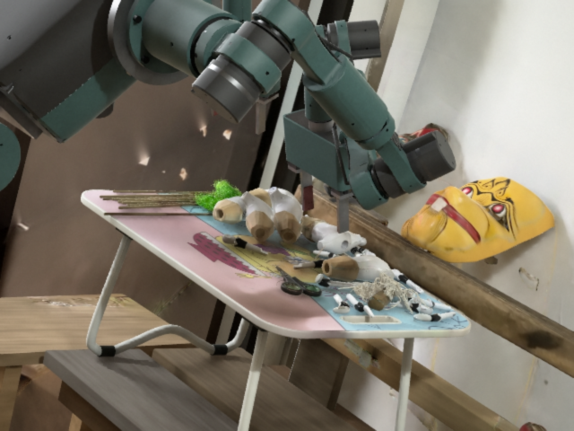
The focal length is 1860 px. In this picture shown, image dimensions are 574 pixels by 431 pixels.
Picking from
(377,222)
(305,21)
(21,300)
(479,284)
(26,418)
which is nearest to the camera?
(305,21)

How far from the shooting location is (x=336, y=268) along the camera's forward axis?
2.838 metres

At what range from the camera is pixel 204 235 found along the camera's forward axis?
9.604ft

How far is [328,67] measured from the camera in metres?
2.354

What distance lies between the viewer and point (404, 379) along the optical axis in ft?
9.357

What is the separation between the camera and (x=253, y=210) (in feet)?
9.800

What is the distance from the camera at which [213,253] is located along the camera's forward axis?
9.334 ft

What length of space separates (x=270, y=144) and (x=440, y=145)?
841mm

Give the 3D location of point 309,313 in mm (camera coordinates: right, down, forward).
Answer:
(33, 141, 2667)

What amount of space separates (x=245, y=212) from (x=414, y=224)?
0.279 meters

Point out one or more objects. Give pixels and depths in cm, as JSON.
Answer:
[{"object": "yellow mask", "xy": [456, 224], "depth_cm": 295.1}, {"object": "white puppet torso", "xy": [350, 273], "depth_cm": 284.6}]

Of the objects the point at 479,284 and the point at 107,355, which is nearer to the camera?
the point at 479,284

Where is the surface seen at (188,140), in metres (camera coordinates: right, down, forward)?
(-0.179, -0.136, 3.396)

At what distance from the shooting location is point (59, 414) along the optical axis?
3.575 m

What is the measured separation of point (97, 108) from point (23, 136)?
1.199m

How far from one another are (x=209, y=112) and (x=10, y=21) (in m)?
0.902

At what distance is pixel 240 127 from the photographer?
3313 millimetres
